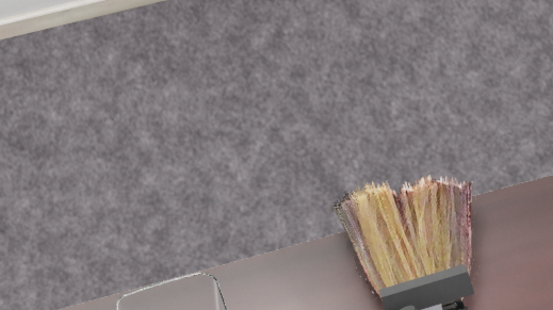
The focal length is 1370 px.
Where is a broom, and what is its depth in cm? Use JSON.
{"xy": [412, 247], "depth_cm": 158.3}
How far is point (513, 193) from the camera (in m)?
1.681
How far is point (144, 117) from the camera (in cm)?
259.7
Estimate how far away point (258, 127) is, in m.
2.563
